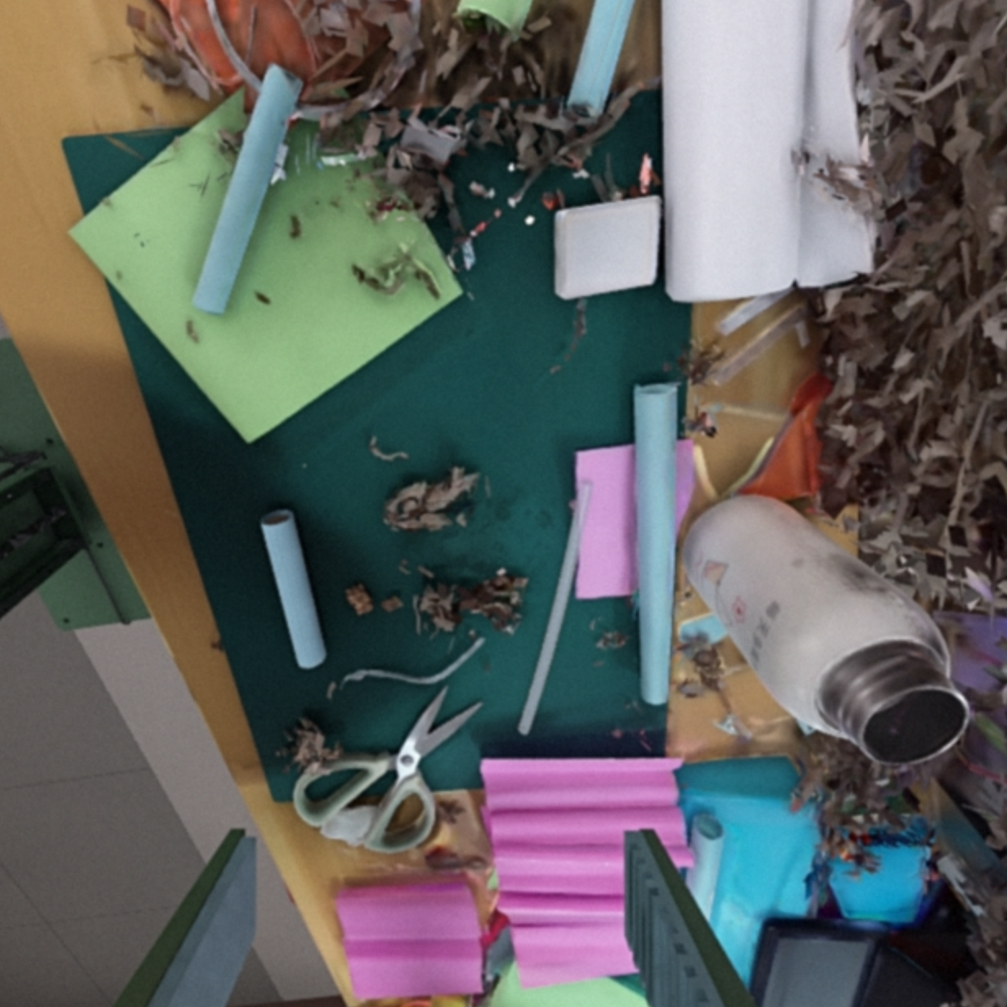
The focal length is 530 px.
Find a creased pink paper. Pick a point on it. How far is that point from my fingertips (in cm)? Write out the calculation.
Where the fingertips would meet: pixel (442, 881), depth: about 12.2 cm
Creased pink paper: pixel (417, 930), depth: about 43.5 cm
Ahead = object depth - fingertip depth = 43.5 - 12.2 = 31.3 cm
Right of the fingertips: about -3.0 cm
Down from the fingertips: about 30.2 cm
Straight-line distance = sqrt(ahead^2 + right^2 + down^2) = sqrt(31.3^2 + (-3.0)^2 + 30.2^2) = 43.6 cm
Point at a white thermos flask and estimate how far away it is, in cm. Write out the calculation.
Position in the image: (796, 618)
Edge pixels: (774, 698), (872, 569)
Apparent size = sqrt((872 - 774)^2 + (698 - 569)^2) = 162 px
True size: about 7.4 cm
Distance from the camera = focal length * true size / apparent size = 530 * 7.4 / 162 = 24.2 cm
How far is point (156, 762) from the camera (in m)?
1.434
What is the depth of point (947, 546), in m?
0.273
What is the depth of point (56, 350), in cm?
28.2
